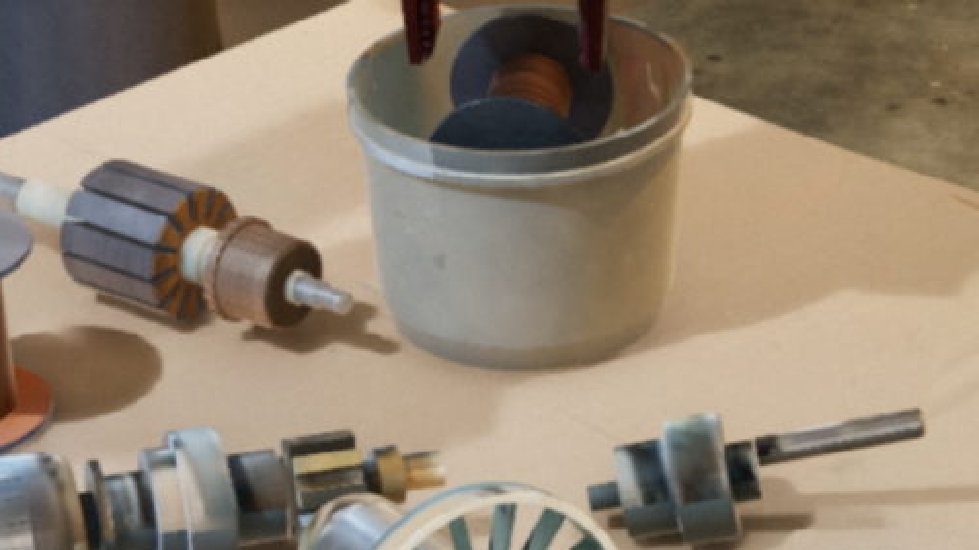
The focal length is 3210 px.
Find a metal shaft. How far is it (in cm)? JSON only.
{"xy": [658, 498], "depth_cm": 94.4}
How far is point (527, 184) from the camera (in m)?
1.002
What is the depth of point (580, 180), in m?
1.004
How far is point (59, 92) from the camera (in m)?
1.605
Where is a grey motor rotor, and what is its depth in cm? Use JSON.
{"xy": [162, 270], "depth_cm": 106.7}
